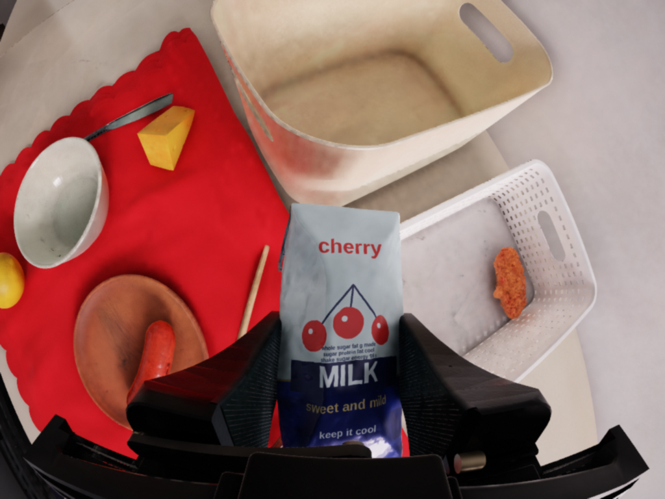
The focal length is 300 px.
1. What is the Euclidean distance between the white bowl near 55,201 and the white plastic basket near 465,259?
44.5 cm
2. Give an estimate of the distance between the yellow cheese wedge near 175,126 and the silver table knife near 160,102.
7.4 cm
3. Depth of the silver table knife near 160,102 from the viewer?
26.6 cm
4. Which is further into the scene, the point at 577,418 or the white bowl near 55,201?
the point at 577,418
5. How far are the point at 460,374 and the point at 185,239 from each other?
25.1 cm
